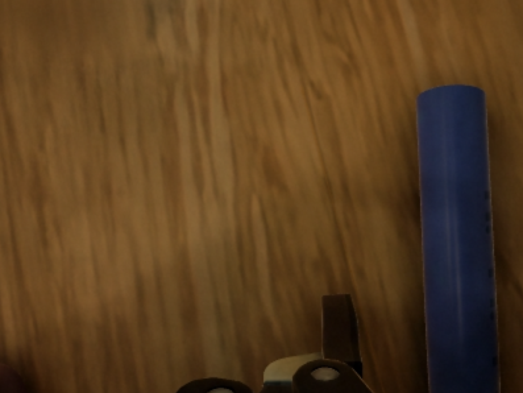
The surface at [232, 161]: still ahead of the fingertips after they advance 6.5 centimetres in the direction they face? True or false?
false

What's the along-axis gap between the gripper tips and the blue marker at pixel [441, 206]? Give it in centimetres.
It's 0.9 centimetres.

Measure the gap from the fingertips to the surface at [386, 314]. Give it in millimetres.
19 millimetres away.

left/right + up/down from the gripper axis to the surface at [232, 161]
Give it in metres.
It's 0.055 metres left and 0.036 metres up.

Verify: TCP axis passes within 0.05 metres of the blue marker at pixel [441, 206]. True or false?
true

